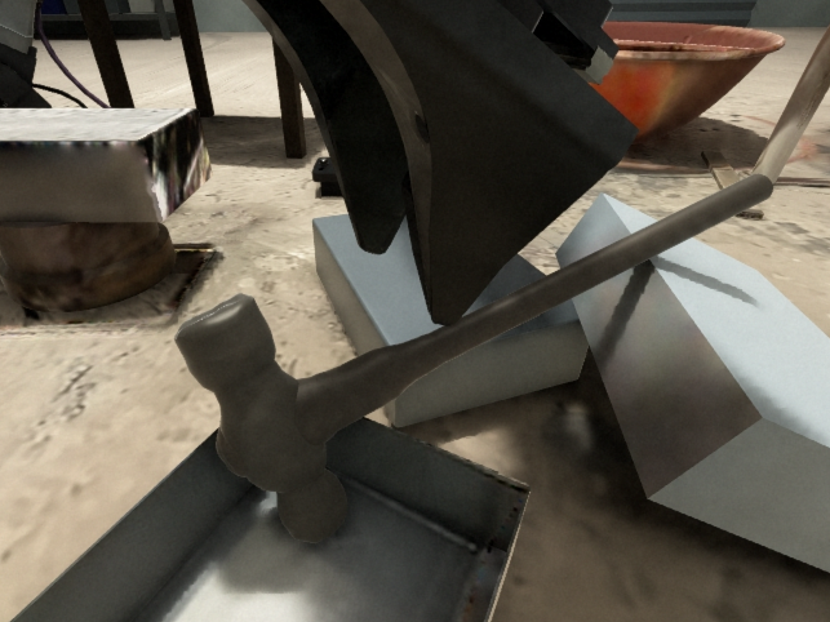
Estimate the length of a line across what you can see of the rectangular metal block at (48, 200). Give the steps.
True size: about 16.7 cm
Edges: (48, 108), (48, 312)
Apparent size = 312 - 108 = 204 px
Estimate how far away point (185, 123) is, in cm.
37.6
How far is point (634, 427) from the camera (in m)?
0.197
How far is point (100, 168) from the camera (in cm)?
32.5
